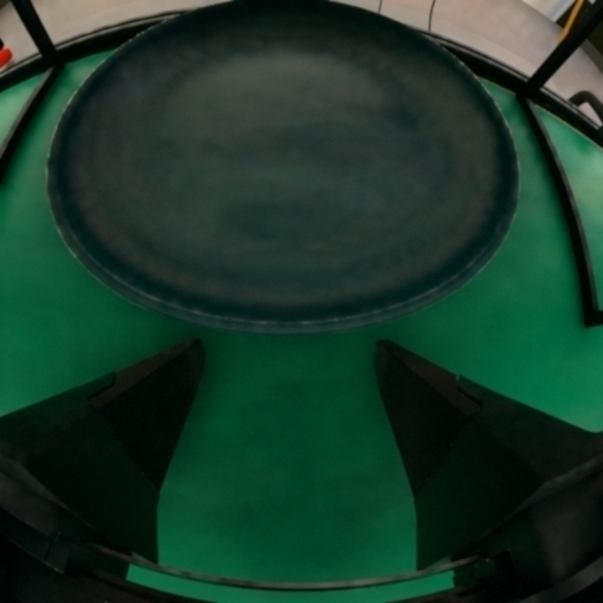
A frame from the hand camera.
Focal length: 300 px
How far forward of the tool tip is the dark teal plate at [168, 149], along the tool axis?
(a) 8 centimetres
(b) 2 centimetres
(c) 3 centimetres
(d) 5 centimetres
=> d
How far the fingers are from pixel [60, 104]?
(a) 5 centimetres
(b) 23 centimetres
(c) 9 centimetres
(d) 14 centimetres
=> b
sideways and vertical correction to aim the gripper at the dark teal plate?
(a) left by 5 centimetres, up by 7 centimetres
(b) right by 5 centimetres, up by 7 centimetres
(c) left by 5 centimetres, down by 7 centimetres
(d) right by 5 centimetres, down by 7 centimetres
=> a
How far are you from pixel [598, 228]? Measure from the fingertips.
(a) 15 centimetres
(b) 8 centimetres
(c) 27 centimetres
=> c
